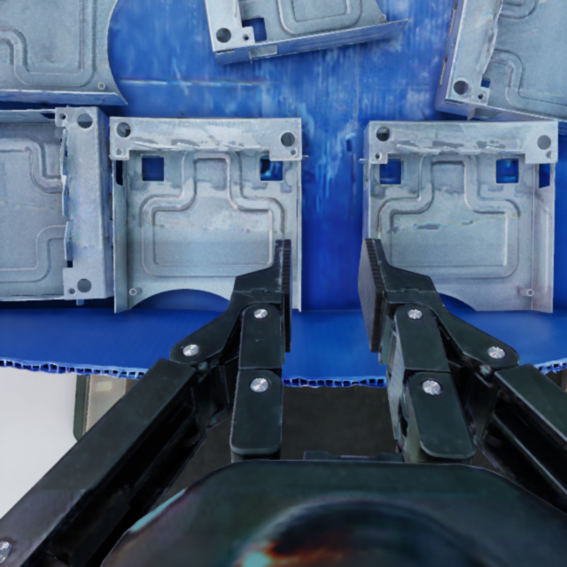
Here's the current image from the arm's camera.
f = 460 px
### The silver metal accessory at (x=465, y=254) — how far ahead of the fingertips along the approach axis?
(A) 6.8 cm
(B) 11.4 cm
(B)

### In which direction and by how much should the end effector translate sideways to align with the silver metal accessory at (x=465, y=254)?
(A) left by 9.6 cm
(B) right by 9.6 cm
(B)

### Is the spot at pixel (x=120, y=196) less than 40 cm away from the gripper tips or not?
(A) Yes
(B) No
(A)

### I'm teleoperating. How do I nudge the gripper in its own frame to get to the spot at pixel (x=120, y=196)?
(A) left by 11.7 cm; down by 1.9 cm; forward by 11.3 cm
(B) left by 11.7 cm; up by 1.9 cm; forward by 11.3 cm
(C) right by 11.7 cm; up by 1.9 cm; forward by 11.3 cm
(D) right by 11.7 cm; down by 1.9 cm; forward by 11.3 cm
(A)

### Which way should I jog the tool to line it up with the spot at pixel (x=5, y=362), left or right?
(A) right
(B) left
(B)

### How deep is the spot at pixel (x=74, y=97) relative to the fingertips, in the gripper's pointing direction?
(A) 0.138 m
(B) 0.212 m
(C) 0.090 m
(A)

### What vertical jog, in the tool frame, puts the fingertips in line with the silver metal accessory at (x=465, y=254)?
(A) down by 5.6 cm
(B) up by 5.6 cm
(A)

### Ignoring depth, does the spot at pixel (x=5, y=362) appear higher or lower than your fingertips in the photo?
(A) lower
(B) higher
(A)

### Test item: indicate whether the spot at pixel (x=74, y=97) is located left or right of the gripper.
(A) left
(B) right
(A)

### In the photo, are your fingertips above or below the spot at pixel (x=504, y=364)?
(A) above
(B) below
(A)

